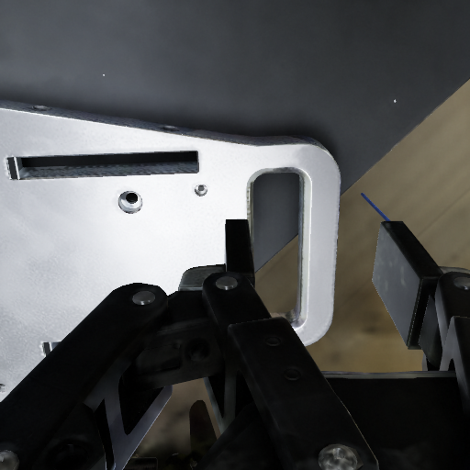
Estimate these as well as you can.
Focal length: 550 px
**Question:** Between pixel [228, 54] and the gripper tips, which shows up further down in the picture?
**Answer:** The gripper tips are further down in the picture.

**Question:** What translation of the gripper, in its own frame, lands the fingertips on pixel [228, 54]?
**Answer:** It needs 2.3 cm to the left, 4.2 cm up and 14.2 cm forward.

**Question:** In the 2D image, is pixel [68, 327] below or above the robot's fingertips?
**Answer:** Pixel [68, 327] appears below the robot's fingertips in the 2D image.

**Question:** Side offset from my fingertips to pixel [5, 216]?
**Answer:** 14.1 cm to the left, roughly.

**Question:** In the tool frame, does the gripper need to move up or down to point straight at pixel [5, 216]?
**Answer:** For pointing at pixel [5, 216], the required vertical shift in the tool frame is down.

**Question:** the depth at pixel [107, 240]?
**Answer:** Close to 30.0 cm.

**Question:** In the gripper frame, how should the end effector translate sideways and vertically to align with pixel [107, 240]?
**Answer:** To center pixel [107, 240] on the tool axis, the gripper moves 8.9 cm to the left and 5.2 cm down.

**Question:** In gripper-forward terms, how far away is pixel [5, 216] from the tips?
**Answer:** Close to 11.7 cm.

